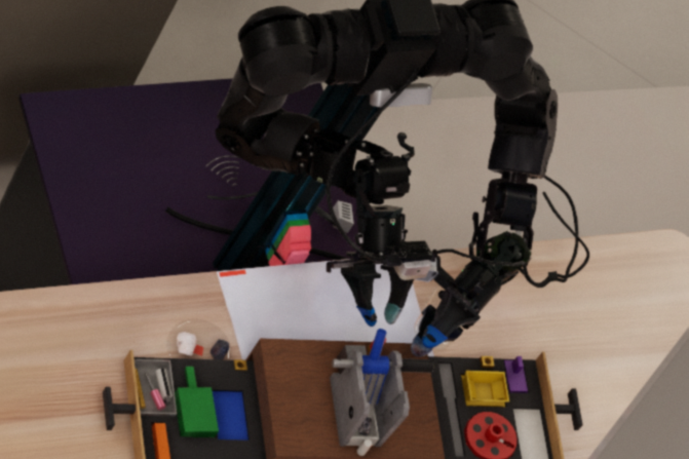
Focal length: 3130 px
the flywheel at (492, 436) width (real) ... 8 centimeters
